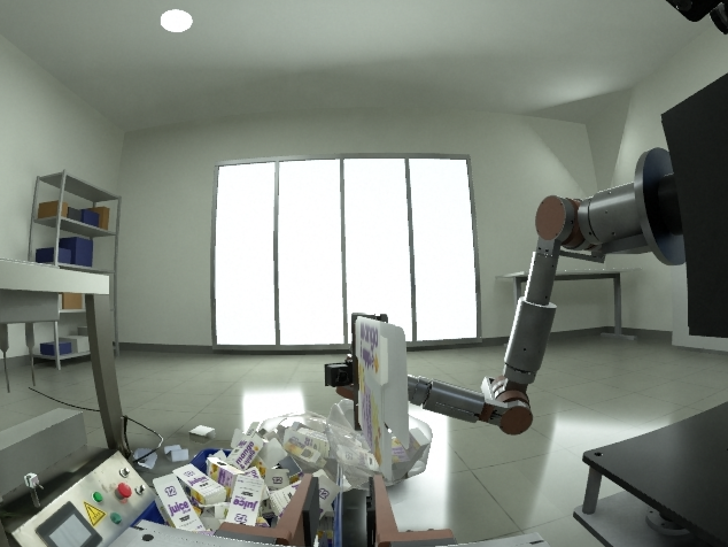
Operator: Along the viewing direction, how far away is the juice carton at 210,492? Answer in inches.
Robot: 28.6 inches or so.
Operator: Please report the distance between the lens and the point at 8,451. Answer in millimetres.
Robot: I'd estimate 436 millimetres.
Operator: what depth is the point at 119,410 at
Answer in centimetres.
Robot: Approximately 80.0 centimetres.
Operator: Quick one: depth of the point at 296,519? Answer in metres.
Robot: Its depth is about 0.126 metres.
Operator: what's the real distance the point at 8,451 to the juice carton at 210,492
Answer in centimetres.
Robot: About 48.1 centimetres.
